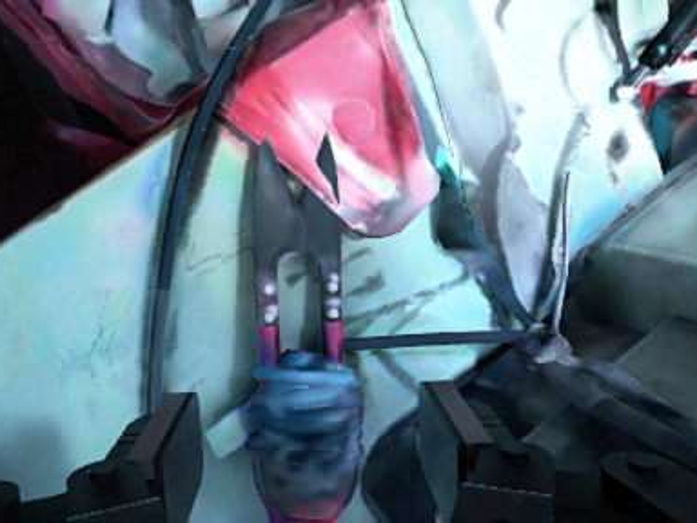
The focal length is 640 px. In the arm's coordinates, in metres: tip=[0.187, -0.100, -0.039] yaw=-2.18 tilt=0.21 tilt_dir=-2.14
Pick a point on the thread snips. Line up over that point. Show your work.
Thread snips: at (294, 420)
Where the gripper would land: (283, 384)
Gap right in the image ≈ 0.002 m
Gap up in the image ≈ -0.010 m
Image right, in the arm's axes = (cos(yaw), sin(yaw)) = (cos(-2.18), sin(-2.18)) = (-0.572, -0.820)
Image up, in the arm's axes = (-sin(yaw), cos(yaw)) = (0.820, -0.572)
Move = gap right · image right + gap up · image up = 0.002 · (-0.572, -0.820) + (-0.010) · (0.820, -0.572) = (-0.009, 0.004) m
New position = tip + move = (0.187, -0.100) + (-0.009, 0.004) = (0.178, -0.096) m
Length of the move = √((-0.009)² + 0.004²) = 0.010 m
Lined up before the move (within 0.02 m)? 0.010 < 0.02, so yes
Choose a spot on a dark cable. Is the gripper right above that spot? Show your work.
Dark cable: at (162, 315)
Where the gripper would land: (283, 384)
Gap right in the image ≈ -0.032 m
Gap up in the image ≈ 0.020 m
Image right, in the arm's axes = (cos(yaw), sin(yaw)) = (cos(-2.18), sin(-2.18)) = (-0.572, -0.820)
Image up, in the arm's axes = (-sin(yaw), cos(yaw)) = (0.820, -0.572)
Move = gap right · image right + gap up · image up = -0.032 · (-0.572, -0.820) + 0.020 · (0.820, -0.572) = (0.035, 0.015) m
New position = tip + move = (0.187, -0.100) + (0.035, 0.015) = (0.222, -0.085) m
Length of the move = √(0.035² + 0.015²) = 0.038 m
Lined up (within 0.02 m)? 0.038 ≥ 0.02, so no
